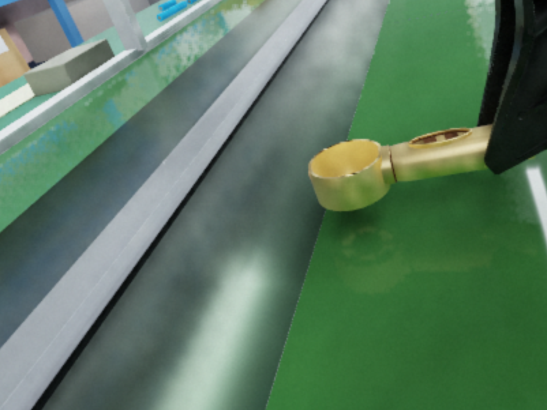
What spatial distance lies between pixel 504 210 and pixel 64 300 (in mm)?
265

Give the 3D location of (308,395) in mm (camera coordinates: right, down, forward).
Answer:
(16, 84, 215)

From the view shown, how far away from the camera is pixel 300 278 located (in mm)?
277

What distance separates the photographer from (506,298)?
22.3cm

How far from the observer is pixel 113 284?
314 mm

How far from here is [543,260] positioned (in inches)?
9.20

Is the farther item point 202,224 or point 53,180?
point 53,180

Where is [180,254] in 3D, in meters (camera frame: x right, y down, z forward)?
(-0.063, 0.033, 0.333)

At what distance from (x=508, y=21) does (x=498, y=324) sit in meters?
0.155

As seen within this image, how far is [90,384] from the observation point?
10.25 inches

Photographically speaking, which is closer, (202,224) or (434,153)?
(434,153)

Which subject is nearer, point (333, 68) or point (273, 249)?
point (273, 249)

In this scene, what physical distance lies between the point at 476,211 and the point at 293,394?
150mm

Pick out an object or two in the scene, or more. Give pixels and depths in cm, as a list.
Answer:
- small box (71, 72): 81.3 cm

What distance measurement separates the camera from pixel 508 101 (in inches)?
8.93

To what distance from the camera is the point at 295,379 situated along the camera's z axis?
0.224 m

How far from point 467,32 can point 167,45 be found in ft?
1.990

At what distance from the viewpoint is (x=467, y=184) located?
302 millimetres
